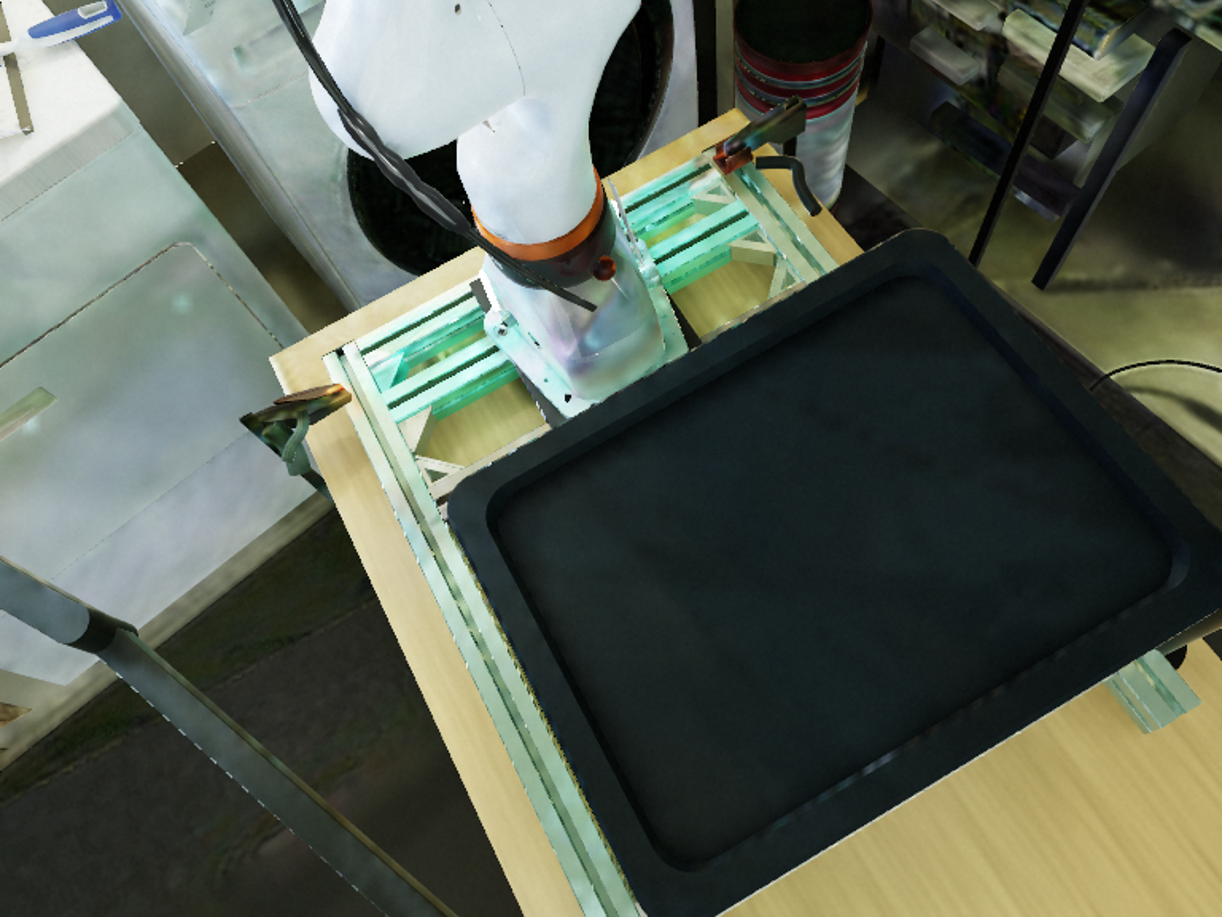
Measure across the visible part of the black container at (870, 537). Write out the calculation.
True size ≈ 46.8 cm
Opposite edges: (547, 720), (1105, 406)
Size in pixels = sqrt((1105 - 547)^2 + (720 - 406)^2) = 640 px
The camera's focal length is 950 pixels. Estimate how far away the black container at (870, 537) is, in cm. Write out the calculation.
Depth = focal length * true size / size in pixels = 950 * 46.8 / 640 = 69.5 cm
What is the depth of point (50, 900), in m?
1.620
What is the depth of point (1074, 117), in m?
1.496
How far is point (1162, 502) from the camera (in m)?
0.667
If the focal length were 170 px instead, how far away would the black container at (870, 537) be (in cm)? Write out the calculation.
Depth = focal length * true size / size in pixels = 170 * 46.8 / 640 = 12.4 cm
